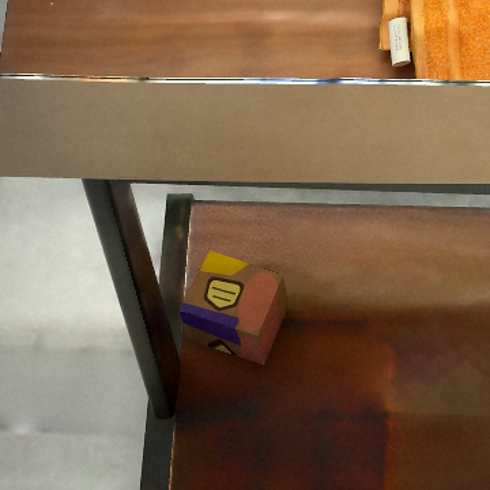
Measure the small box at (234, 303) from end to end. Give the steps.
Actual size ≈ 9.9 cm
Edges: (219, 349), (248, 262)
Apparent size = √((248 − 219)² + (349 − 262)²) = 92 px
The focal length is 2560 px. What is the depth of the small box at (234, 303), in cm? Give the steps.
Distance = focal length × actual size ÷ apparent size = 2560 × 9.9 ÷ 92 = 275.5 cm
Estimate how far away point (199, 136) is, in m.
1.911
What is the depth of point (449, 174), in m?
1.991
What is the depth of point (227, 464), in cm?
258.8
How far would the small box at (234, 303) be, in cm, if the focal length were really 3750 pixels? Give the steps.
Distance = focal length × actual size ÷ apparent size = 3750 × 9.9 ÷ 92 = 403.5 cm
